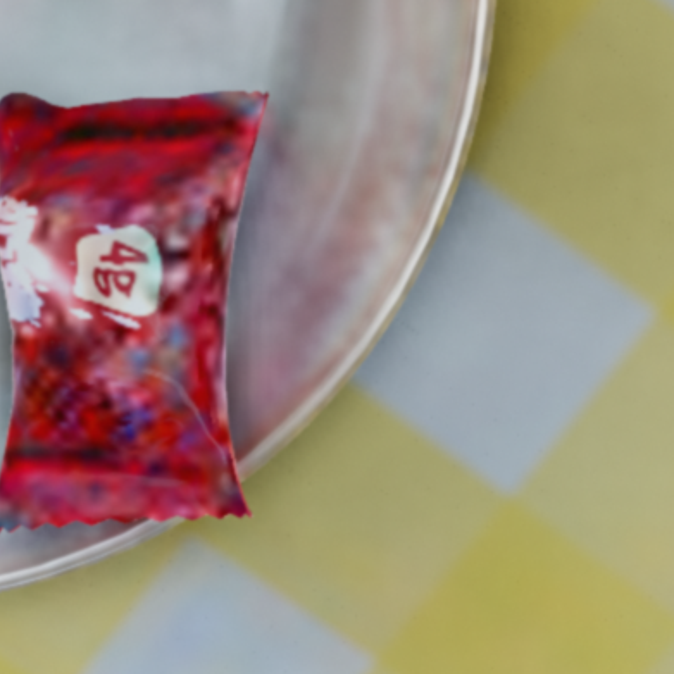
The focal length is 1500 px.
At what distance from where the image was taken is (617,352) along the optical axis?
0.555ft

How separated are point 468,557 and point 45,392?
0.179 feet

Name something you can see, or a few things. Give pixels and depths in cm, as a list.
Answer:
- red wrapped candy [143,371]: 15.3 cm

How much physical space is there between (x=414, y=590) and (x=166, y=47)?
0.071 meters

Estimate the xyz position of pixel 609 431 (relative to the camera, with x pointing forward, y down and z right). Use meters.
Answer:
(0.173, 0.011, 0.031)

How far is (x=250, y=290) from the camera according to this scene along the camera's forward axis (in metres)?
0.163

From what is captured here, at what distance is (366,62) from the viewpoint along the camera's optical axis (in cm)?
15.3

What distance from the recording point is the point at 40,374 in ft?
0.514

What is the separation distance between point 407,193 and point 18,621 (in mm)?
76

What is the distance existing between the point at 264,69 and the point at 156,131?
0.043 ft

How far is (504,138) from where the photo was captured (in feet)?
0.530

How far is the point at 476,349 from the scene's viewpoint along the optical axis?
0.170 metres

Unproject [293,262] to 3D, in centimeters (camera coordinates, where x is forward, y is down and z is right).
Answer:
(16.0, -0.8, -0.5)

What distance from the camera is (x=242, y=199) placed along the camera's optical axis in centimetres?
15.7

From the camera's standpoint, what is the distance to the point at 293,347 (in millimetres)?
159
